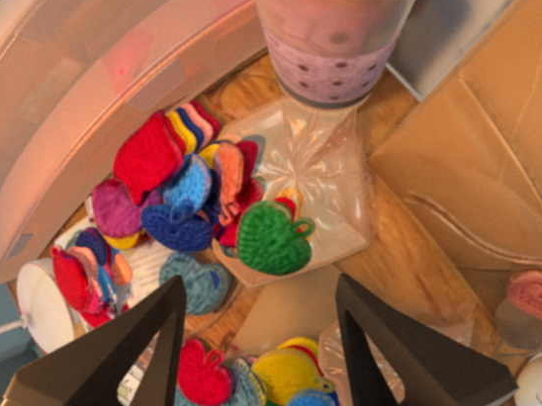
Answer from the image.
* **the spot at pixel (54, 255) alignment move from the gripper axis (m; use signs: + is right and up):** [-0.141, -0.016]
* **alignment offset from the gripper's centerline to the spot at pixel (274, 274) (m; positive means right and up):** [0.007, -0.030]
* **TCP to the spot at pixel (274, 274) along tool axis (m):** 0.040
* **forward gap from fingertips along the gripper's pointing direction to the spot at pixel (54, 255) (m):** 0.034
